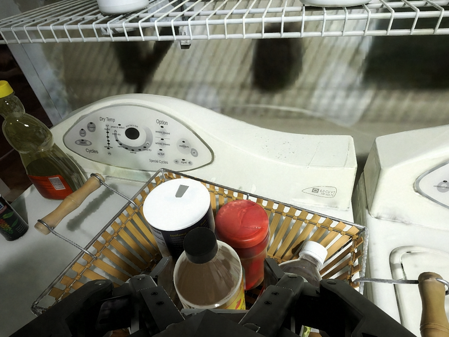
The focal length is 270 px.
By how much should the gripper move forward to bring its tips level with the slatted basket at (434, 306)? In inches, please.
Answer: Around 1.5in forward.
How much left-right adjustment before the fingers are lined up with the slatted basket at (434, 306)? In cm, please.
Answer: For the slatted basket at (434, 306): 18.4cm right.
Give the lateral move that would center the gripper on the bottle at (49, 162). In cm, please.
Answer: My estimate is 31.6cm left.
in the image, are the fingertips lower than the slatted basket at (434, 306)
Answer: No.
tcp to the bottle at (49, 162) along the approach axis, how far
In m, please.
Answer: The bottle at (49, 162): 0.298m.
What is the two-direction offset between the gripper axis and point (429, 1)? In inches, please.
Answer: Move 10.2in right and 11.0in up.
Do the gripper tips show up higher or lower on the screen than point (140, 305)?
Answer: In the camera image, the gripper tips appear higher than point (140, 305).
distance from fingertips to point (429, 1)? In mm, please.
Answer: Something like 404mm.
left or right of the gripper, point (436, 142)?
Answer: I'm going with right.
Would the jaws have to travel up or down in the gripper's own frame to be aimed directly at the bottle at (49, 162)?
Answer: Move up.
